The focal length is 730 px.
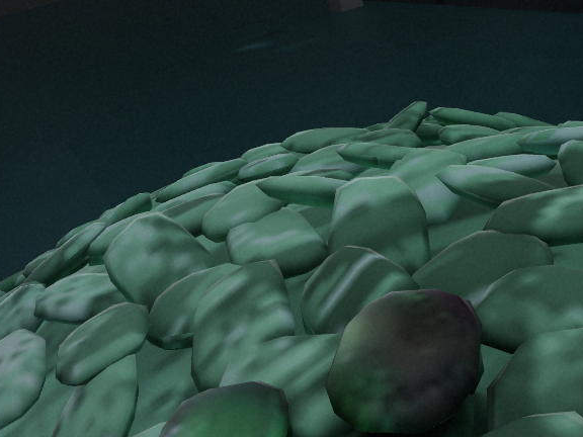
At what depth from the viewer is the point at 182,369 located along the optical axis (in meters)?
0.211

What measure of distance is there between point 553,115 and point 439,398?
38.4cm

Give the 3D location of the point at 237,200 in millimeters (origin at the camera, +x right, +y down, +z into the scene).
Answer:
(-18, -6, 246)

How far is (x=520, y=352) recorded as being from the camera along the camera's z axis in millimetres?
148

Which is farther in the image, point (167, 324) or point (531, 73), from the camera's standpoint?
point (531, 73)

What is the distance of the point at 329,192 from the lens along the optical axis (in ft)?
0.749

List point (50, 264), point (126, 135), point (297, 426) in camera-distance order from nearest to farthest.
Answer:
1. point (297, 426)
2. point (50, 264)
3. point (126, 135)

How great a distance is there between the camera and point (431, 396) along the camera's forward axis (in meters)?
0.127

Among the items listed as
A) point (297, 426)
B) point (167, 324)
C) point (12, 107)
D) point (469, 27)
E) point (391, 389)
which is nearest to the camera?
point (391, 389)

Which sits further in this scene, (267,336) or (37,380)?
(37,380)

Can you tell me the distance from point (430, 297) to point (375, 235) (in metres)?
0.058

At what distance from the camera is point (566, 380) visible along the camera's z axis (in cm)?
13.8

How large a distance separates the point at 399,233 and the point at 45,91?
87.7cm

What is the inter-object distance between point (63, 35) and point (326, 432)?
1.542 meters

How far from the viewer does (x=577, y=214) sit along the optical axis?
0.182 metres

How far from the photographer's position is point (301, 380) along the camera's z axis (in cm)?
16.0

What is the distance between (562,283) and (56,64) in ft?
3.800

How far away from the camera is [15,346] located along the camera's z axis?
230mm

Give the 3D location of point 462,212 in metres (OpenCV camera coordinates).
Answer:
(0.059, -0.002, 0.251)

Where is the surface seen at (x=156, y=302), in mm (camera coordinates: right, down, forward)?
(-42, 26, 227)

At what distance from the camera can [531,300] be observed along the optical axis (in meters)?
0.157

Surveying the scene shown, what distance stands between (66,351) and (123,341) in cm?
2.2

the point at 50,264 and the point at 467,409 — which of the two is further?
the point at 50,264
